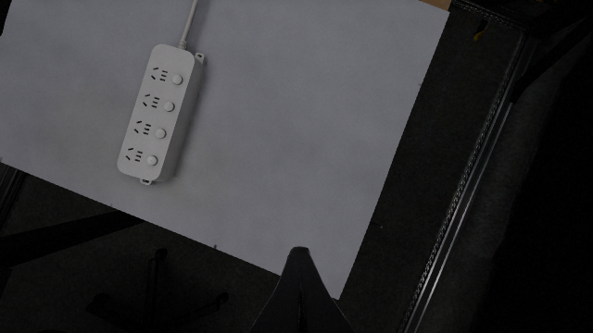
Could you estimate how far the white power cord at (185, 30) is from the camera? 305 millimeters.
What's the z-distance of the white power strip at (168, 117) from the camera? 294 millimeters.
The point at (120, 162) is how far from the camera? 293 millimeters.
